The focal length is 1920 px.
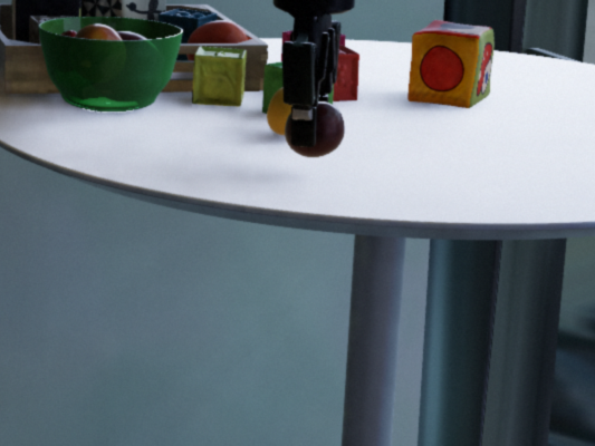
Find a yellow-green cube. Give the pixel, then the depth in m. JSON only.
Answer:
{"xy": [210, 73], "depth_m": 2.096}

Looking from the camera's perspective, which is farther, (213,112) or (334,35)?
(213,112)

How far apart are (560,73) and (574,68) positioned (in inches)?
1.65

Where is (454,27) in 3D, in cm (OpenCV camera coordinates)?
(17.8, -22.2, 218.1)

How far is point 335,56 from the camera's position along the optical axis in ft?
5.933

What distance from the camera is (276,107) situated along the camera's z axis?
6.379 feet

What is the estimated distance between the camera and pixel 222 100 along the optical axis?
2103 millimetres

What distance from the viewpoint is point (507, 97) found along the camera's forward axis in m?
2.231

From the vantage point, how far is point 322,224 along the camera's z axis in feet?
5.578

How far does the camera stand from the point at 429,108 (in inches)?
84.53

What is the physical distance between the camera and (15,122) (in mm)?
1974

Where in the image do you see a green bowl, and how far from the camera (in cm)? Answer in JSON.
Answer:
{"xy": [99, 68], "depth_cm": 198.7}

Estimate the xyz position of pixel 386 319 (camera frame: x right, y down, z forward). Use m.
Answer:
(0.100, 0.108, 2.153)

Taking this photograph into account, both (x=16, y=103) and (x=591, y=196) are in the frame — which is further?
(x=16, y=103)

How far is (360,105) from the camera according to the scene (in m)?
2.145

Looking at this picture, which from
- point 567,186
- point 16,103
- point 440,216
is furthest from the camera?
point 16,103

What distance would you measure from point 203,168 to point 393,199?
0.193m

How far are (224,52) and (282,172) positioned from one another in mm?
343

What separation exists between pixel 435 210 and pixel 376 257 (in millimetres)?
418
